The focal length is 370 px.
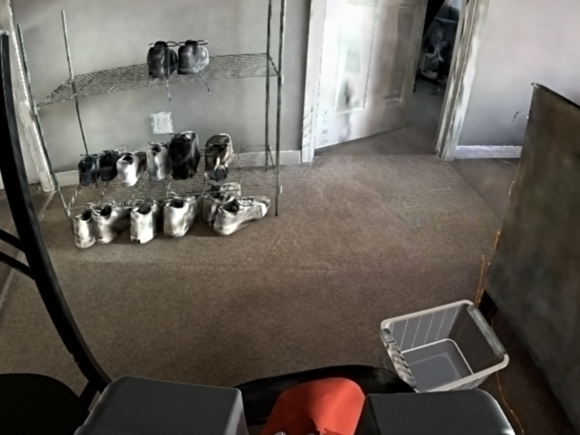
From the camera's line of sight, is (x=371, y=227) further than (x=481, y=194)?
No

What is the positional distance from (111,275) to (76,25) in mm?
1134

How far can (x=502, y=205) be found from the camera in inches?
65.71

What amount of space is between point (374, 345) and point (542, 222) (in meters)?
0.60

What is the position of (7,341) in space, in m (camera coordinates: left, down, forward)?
(0.998, 0.407, 0.968)

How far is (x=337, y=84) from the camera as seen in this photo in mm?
1876

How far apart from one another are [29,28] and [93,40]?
351 mm

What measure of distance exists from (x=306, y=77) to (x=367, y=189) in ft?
2.01

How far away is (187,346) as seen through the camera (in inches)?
40.18

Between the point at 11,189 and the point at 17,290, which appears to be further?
the point at 17,290

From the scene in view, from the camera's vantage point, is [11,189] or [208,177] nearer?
[11,189]

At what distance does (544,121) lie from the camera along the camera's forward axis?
2.139 feet

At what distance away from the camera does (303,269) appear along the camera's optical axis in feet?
4.25

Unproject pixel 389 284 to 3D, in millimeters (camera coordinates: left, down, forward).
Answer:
(-348, 232, 1237)

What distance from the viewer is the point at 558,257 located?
27.10 inches

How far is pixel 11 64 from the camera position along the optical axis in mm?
1289

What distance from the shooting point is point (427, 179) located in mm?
1837
